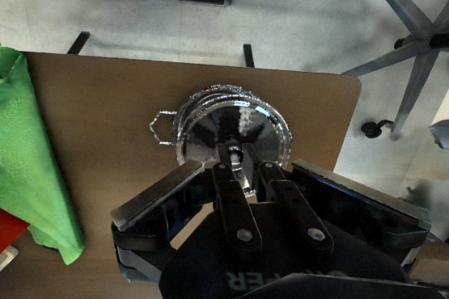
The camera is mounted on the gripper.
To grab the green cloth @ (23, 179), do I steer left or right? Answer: It's left for the green cloth.
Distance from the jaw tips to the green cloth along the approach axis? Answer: Close to 5.1 centimetres.
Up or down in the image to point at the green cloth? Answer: Down, as the camera sees it.
